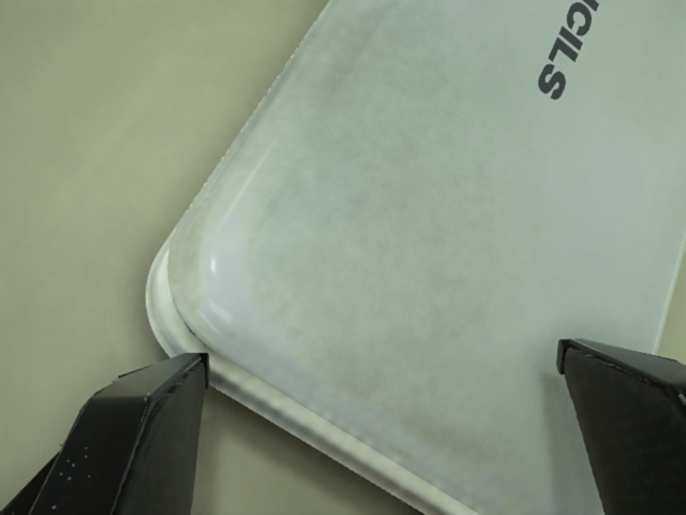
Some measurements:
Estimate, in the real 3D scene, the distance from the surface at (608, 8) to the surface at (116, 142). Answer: approx 4.1 inches
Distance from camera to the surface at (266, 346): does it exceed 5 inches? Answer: nope
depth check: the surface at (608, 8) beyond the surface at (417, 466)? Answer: yep
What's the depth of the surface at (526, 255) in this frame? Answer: Estimated at 4.7 inches.
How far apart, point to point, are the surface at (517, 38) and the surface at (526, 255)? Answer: Somewhere around 1.7 inches.
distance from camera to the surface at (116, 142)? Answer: Close to 5.1 inches.
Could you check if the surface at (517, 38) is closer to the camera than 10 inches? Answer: yep
